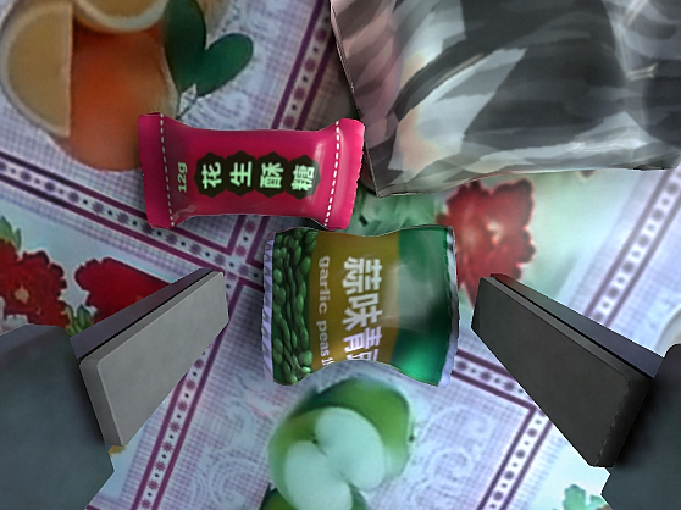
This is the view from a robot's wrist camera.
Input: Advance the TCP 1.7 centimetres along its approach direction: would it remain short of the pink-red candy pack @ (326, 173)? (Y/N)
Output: N.
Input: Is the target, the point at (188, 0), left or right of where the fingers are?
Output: Left.
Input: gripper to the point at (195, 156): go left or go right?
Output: Left.
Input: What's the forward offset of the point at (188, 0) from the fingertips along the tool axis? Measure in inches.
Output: ~1.4 inches.
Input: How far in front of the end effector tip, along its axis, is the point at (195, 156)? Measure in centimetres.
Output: ~0.6 centimetres.
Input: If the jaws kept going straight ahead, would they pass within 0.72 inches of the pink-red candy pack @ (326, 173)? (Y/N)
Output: N.
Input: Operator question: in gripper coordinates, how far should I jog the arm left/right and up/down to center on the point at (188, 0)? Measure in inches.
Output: 2.1 inches to the left; 3.6 inches up.
